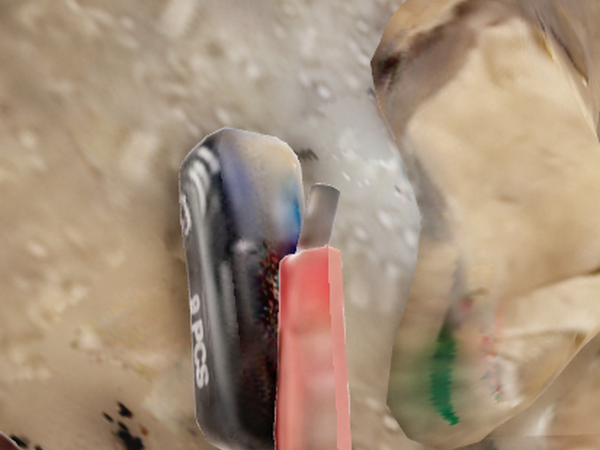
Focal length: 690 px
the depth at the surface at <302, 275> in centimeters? 18.8
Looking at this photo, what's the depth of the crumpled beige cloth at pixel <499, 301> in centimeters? 27.0
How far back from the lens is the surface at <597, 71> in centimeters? 38.6
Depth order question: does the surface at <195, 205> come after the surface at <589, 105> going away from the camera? no
